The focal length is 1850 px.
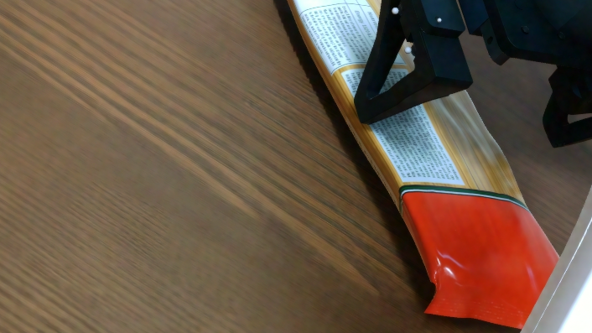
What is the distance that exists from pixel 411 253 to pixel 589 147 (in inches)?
6.98

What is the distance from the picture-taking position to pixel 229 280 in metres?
0.759

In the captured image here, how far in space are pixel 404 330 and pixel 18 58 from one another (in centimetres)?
20.5

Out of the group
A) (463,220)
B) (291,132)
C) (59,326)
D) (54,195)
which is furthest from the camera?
(291,132)

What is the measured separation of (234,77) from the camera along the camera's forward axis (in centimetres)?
86.6

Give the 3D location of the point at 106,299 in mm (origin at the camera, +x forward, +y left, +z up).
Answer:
(719, 74, -52)

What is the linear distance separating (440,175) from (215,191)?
0.102m

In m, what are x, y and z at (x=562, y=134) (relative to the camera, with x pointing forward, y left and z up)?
(0.885, -0.128, 0.015)

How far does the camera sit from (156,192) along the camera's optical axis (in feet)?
2.557

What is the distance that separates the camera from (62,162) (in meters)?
0.766

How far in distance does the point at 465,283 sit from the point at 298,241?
75 millimetres

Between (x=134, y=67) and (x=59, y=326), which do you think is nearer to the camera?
(x=59, y=326)

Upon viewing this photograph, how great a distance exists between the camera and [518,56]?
2.485 feet

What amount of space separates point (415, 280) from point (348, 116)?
85 millimetres

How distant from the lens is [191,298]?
0.741 m

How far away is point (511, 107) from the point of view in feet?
3.144

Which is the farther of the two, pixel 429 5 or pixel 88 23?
pixel 88 23

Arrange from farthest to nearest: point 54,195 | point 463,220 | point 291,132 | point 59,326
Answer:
1. point 291,132
2. point 463,220
3. point 54,195
4. point 59,326

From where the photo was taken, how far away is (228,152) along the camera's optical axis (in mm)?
822

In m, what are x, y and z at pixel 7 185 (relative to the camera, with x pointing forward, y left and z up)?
(0.740, 0.116, -0.008)

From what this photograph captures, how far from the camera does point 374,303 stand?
2.596ft

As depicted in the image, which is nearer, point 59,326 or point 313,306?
point 59,326

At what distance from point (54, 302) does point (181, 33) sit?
207mm
